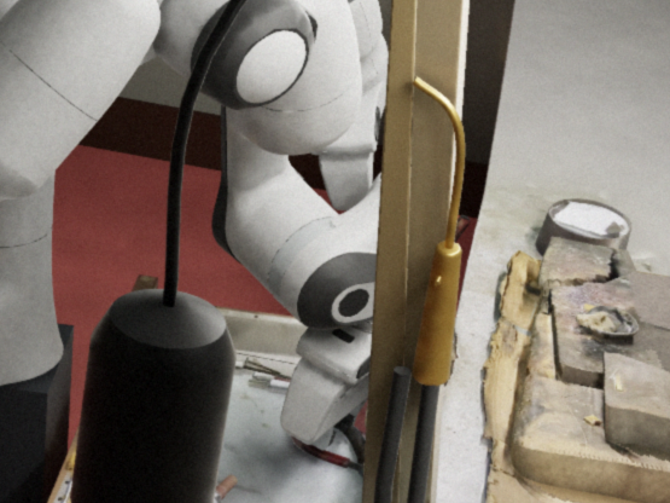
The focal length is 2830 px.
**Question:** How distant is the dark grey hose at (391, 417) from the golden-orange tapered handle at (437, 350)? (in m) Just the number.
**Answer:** 0.06

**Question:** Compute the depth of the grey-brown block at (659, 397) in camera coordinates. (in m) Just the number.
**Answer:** 2.38

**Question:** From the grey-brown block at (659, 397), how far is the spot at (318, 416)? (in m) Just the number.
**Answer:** 0.39

